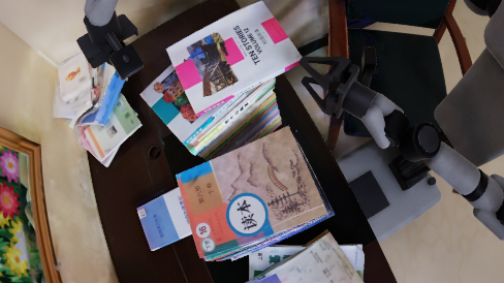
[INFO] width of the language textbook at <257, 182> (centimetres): 18.1
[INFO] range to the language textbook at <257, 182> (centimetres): 50.8
